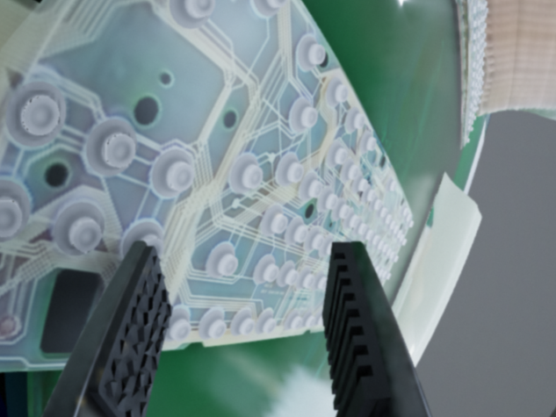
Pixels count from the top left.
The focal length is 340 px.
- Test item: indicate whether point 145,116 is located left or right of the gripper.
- left
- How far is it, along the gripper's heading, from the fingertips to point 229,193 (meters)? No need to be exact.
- 0.03 metres
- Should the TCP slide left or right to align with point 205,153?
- left
